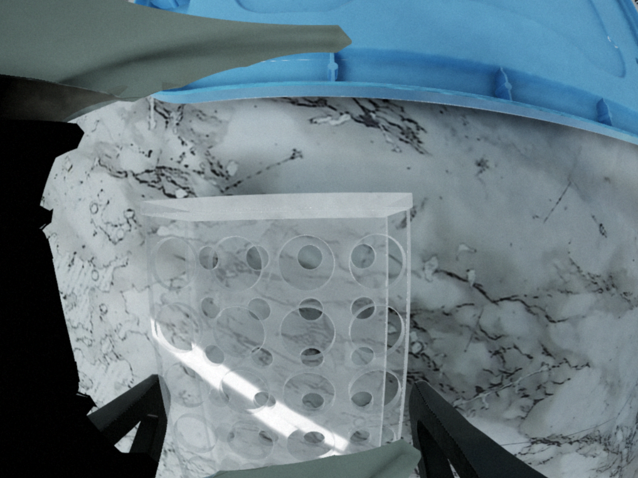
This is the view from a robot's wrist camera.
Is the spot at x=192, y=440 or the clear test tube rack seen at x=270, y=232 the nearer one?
clear test tube rack seen at x=270, y=232
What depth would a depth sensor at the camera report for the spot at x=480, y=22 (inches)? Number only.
4
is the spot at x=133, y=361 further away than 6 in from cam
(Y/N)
N
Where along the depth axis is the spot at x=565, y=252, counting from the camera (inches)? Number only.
4
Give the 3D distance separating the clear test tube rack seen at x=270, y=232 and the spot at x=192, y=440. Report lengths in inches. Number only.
4
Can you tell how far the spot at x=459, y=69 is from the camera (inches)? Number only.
4
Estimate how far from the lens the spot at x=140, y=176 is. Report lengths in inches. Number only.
4
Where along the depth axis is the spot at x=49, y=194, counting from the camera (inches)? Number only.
4
